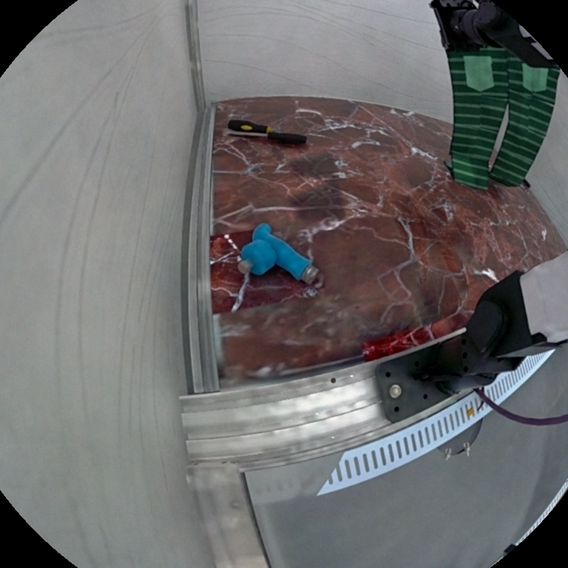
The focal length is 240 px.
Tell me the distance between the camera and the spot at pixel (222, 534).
Around 6 in
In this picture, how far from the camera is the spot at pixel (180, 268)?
Around 13 in
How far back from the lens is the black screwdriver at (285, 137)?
Around 16 in
